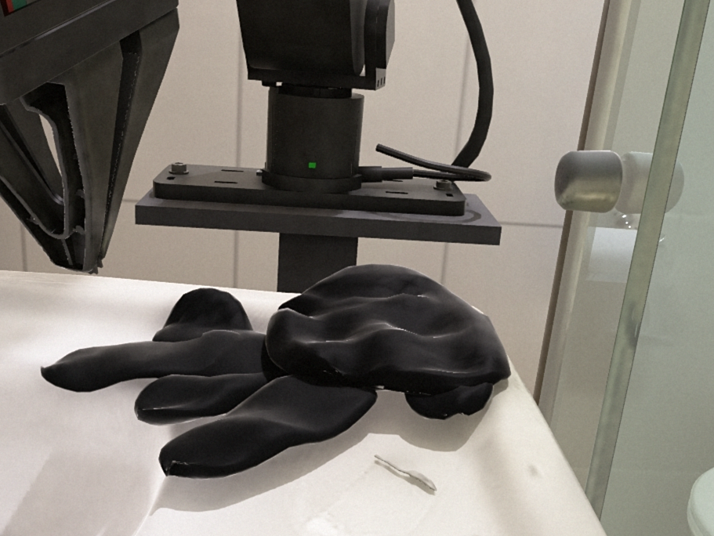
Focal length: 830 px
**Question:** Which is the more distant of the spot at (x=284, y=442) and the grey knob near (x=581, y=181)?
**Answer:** the grey knob near (x=581, y=181)

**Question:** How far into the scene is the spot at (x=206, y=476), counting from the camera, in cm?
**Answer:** 21.6 cm

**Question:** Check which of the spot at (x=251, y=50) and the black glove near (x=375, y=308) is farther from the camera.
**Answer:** the spot at (x=251, y=50)

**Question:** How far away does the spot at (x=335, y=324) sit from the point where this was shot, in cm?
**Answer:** 29.0 cm

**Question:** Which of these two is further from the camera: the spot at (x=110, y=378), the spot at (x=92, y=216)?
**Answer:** the spot at (x=110, y=378)

